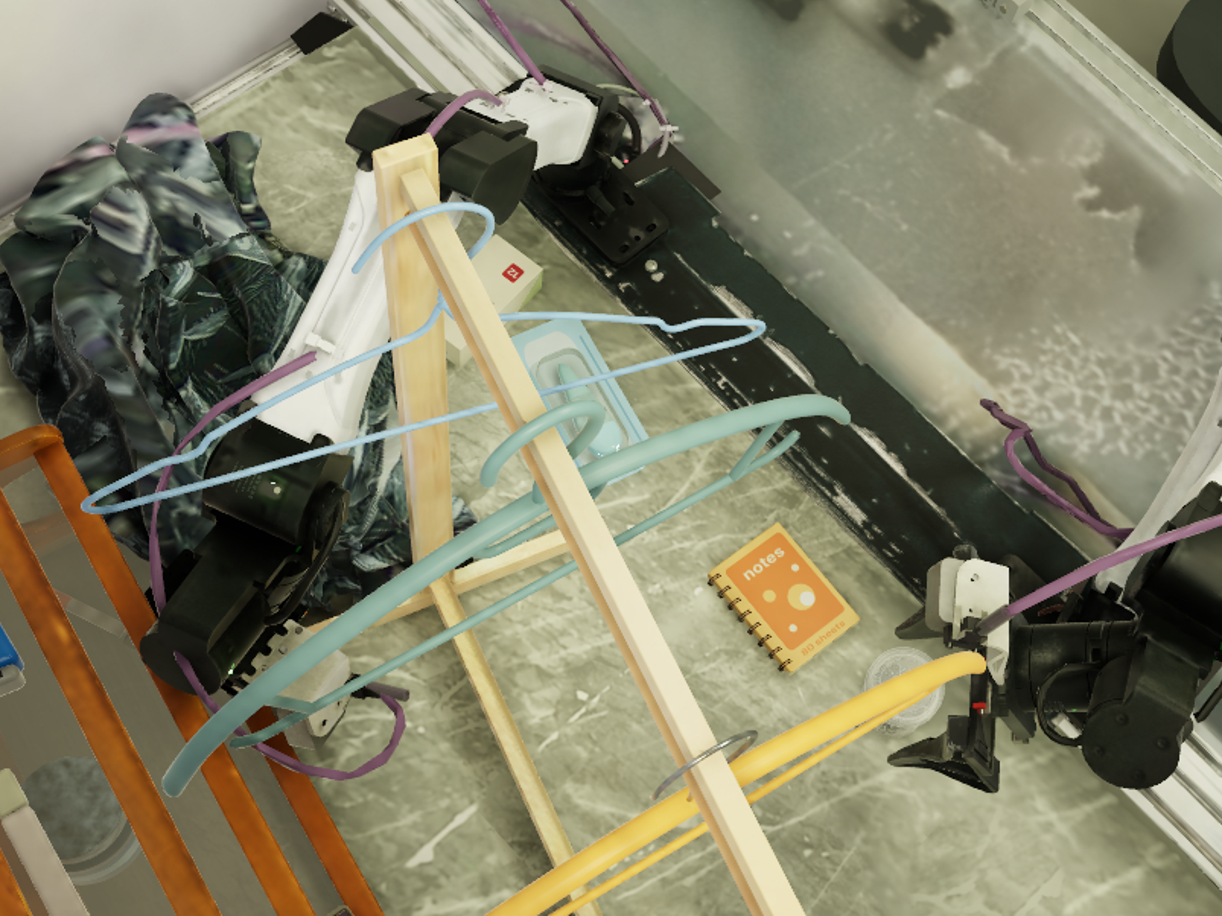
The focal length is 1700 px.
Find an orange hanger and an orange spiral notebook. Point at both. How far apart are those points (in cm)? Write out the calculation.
Orange hanger: pixel (903, 690), depth: about 83.2 cm
Orange spiral notebook: pixel (786, 603), depth: about 135.0 cm
Difference across the image: about 6.0 cm
Depth difference = 135.0 - 83.2 = 51.8 cm
Total distance = sqrt(difference across the image^2 + depth difference^2) = sqrt(6.0^2 + 51.8^2) = 52.1 cm
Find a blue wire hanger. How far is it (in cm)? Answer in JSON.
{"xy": [382, 434], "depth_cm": 95.7}
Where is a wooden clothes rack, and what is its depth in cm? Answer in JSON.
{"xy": [554, 484], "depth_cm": 72.9}
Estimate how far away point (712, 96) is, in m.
1.585
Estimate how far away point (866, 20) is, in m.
1.665
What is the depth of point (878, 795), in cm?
130.0
